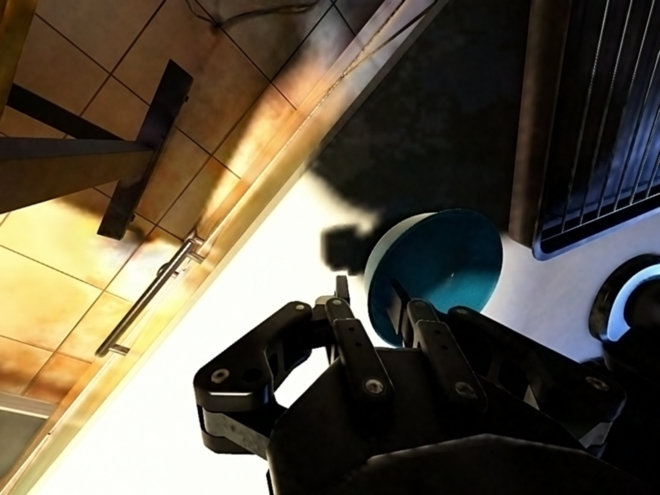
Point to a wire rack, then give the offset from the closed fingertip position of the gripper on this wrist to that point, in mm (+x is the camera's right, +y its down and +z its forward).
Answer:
[620,47], offset (175, -167, -4)

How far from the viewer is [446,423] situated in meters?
0.066

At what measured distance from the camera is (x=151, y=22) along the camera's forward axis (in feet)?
2.514

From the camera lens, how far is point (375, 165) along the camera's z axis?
0.177 m

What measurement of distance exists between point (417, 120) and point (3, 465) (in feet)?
5.598

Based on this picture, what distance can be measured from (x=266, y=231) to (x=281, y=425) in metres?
0.125

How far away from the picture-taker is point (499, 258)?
0.625ft

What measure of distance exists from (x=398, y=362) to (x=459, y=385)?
0.86 inches

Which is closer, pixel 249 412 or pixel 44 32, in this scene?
pixel 249 412

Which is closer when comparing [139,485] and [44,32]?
[139,485]

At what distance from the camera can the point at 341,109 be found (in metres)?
0.220

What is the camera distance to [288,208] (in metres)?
0.169

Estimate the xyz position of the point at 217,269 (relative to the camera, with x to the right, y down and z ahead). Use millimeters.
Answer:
(-88, 17, 190)

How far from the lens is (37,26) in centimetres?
70.2

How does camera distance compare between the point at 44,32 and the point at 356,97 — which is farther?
the point at 44,32

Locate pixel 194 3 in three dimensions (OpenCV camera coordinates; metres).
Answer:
(-0.433, -0.782, 0.780)

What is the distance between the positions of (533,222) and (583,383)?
178 millimetres

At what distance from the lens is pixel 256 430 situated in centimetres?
6.8
